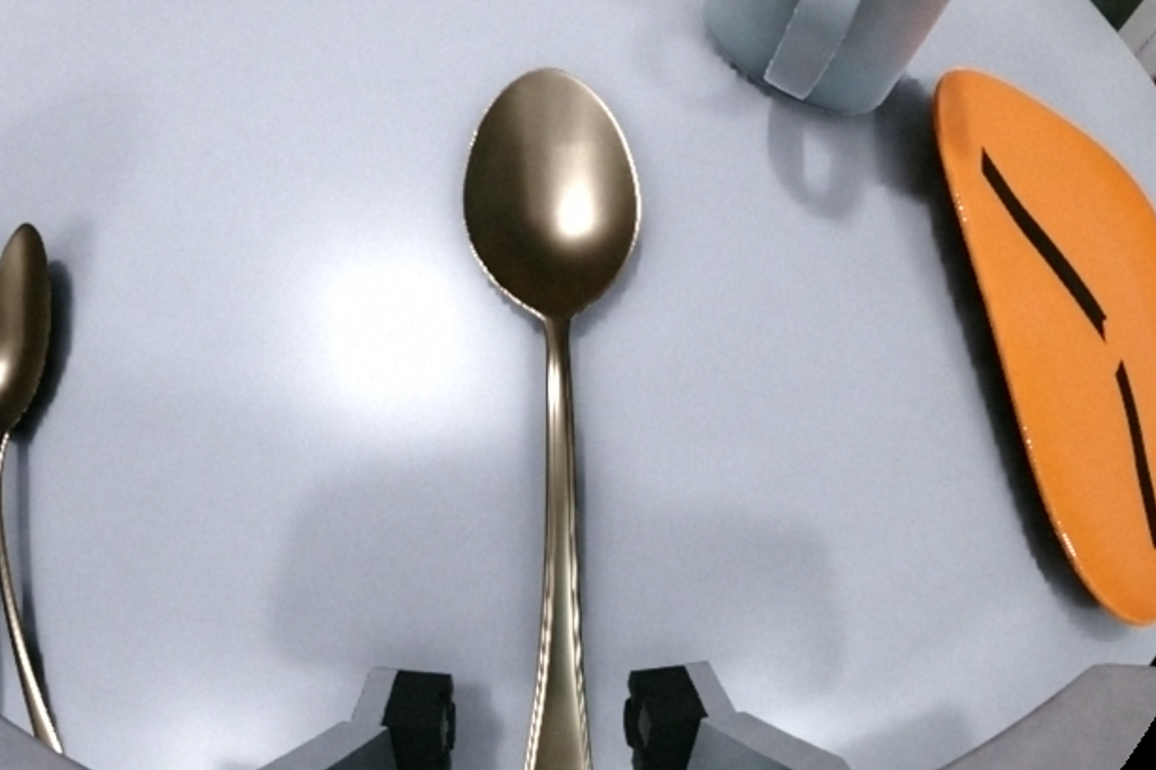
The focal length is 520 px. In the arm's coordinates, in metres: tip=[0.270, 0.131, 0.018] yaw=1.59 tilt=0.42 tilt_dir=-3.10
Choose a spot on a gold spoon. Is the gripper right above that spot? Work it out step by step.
Gold spoon: at (543, 177)
Spot straight below the gripper: (538, 681)
Gap right in the image ≈ 0.002 m
Gap up in the image ≈ 0.121 m
Image right, in the arm's axes = (cos(yaw), sin(yaw)) = (cos(1.59), sin(1.59)) = (-0.019, 1.000)
Image up, in the arm's axes = (-sin(yaw), cos(yaw)) = (-1.000, -0.019)
Move = gap right · image right + gap up · image up = 0.002 · (-0.019, 1.000) + 0.121 · (-1.000, -0.019) = (-0.121, 0.000) m
Target = tip + move = (0.270, 0.131) + (-0.121, 0.000) = (0.149, 0.131) m
Distance to move = √((-0.121)² + 0.000²) = 0.121 m
Lined up (within 0.02 m)? 0.121 ≥ 0.02, so no
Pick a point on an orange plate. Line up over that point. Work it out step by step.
Orange plate: at (1085, 394)
Spot straight below the gripper: (538, 681)
Gap right in the image ≈ 0.201 m
Gap up in the image ≈ 0.051 m
Image right, in the arm's axes = (cos(yaw), sin(yaw)) = (cos(1.59), sin(1.59)) = (-0.019, 1.000)
Image up, in the arm's axes = (-sin(yaw), cos(yaw)) = (-1.000, -0.019)
Move = gap right · image right + gap up · image up = 0.201 · (-0.019, 1.000) + 0.051 · (-1.000, -0.019) = (-0.055, 0.200) m
Target = tip + move = (0.270, 0.131) + (-0.055, 0.200) = (0.215, 0.331) m
Distance to move = √((-0.055)² + 0.200²) = 0.207 m
Lined up to begin with (within 0.02 m)? 0.207 ≥ 0.02, so no
